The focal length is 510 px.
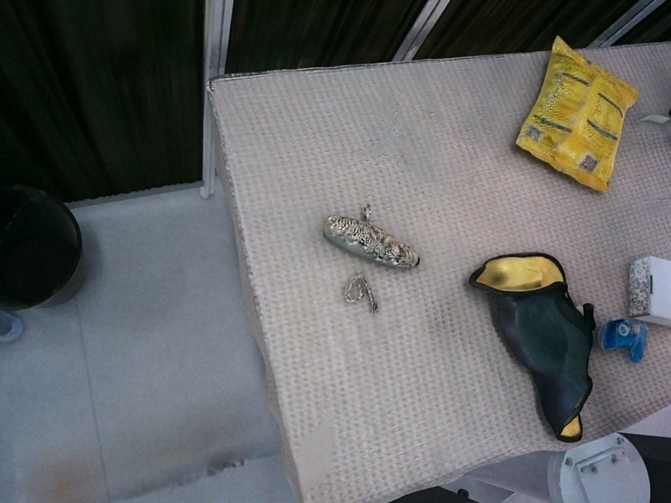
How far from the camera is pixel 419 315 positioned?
2.267 ft

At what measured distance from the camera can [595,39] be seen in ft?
4.266

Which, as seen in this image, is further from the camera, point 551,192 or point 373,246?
point 551,192

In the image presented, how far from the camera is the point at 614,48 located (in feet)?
3.019

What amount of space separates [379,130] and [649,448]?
93.4 centimetres

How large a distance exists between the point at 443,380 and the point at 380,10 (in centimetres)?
70.9

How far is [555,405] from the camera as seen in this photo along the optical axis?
0.648 m

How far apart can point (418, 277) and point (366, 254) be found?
0.093m

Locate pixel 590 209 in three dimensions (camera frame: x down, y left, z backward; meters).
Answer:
(-0.067, -0.409, -0.811)

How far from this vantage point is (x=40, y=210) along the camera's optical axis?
112.9 cm

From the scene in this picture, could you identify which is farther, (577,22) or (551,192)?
(577,22)

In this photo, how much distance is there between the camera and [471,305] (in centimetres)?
71.4

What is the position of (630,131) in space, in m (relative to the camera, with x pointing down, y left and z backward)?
(-0.208, -0.510, -0.876)

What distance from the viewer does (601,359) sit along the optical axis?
0.744m

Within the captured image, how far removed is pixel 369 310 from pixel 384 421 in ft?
0.465

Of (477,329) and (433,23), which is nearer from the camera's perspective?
(477,329)

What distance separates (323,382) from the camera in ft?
2.084
